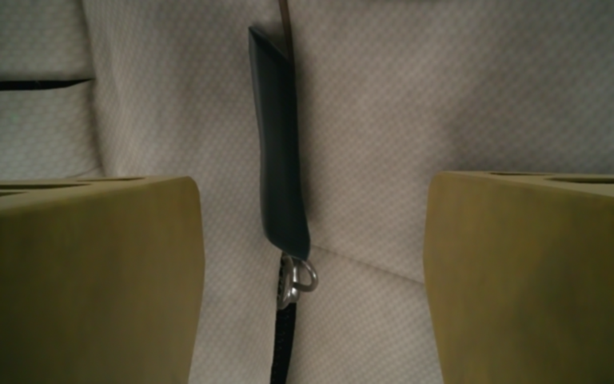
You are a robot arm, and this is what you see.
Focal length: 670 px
Point (560, 164) and point (295, 100): distance? I need it in centimeters.

3.2

How far is point (458, 117) from me, looking through this camera? I need it in centimeters.

7.9

If I'm looking through this camera, how far away is point (197, 231)? I need it in centimeters.

7.7

Given 4 cm, is point (560, 164) nearer the camera than that?

no

